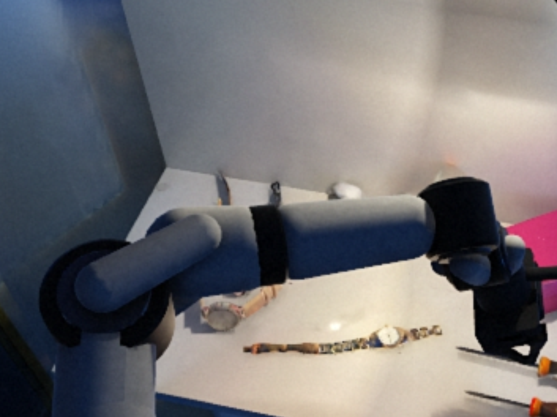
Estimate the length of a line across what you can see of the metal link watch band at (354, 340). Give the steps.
Physical size ≈ 25.3 cm
Edge pixels: (243, 351), (441, 332)
Apparent size = sqrt((441 - 243)^2 + (351 - 332)^2) = 199 px
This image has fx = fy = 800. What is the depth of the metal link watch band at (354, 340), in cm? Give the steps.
Distance = focal length * physical size / apparent size = 800 * 25.3 / 199 = 101.7 cm
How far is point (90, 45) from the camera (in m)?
1.097
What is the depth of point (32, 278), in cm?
160.4
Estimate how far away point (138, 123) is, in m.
1.197
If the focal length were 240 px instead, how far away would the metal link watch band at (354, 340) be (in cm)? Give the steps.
Distance = focal length * physical size / apparent size = 240 * 25.3 / 199 = 30.5 cm
